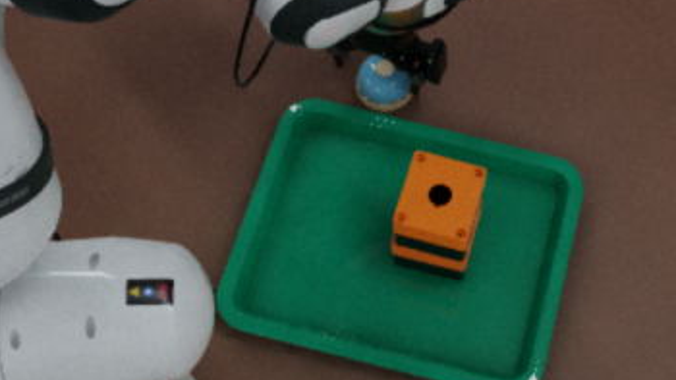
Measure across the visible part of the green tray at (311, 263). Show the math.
Physical span: about 33.5 cm
Edges: (247, 206), (561, 285)
Span in the image = sqrt((561 - 247)^2 + (285 - 206)^2) = 324 px
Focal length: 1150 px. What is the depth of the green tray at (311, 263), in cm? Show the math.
Depth = focal length * physical span / span in the image = 1150 * 33.5 / 324 = 118.9 cm
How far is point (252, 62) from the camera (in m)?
1.301
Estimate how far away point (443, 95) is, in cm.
129.8
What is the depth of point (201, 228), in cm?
120.9
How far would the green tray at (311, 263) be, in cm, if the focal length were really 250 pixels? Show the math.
Depth = focal length * physical span / span in the image = 250 * 33.5 / 324 = 25.8 cm
